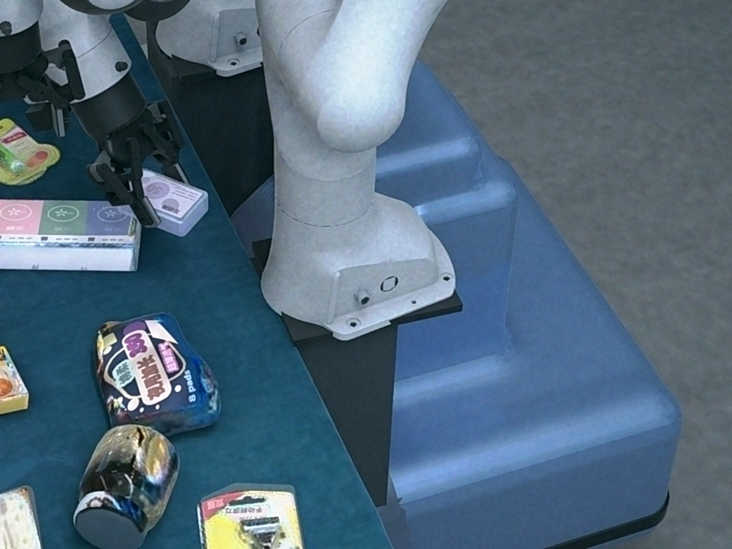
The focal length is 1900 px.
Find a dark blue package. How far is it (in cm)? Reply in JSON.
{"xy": [145, 388], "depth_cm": 203.1}
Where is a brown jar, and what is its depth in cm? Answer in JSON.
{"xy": [129, 456], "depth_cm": 189.5}
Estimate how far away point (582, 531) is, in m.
2.651
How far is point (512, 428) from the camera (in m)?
2.521
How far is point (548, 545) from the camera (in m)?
2.640
